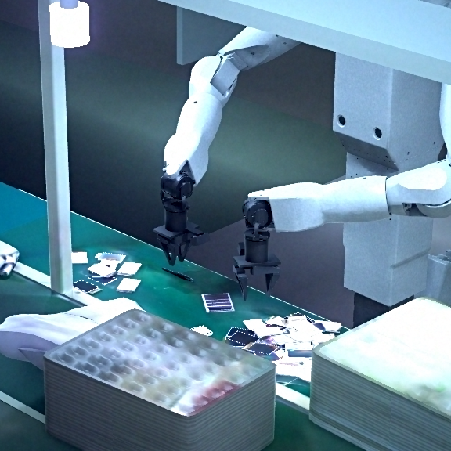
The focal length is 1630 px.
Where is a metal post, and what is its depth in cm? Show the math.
Location: (56, 253)
Edges: (44, 147), (67, 146)
Size in pixels = sqrt((67 - 44)^2 + (147 - 146)^2) = 23 px
Physical size ≈ 5.5 cm
Distance from the camera = focal length * physical size / size in pixels = 1630 * 5.5 / 23 = 389.8 cm
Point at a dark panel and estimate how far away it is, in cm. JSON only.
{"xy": [259, 348], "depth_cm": 382.0}
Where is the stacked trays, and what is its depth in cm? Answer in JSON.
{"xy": [270, 385], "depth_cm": 341.7}
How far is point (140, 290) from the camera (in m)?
4.127
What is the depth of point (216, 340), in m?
3.516
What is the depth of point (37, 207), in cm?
459.4
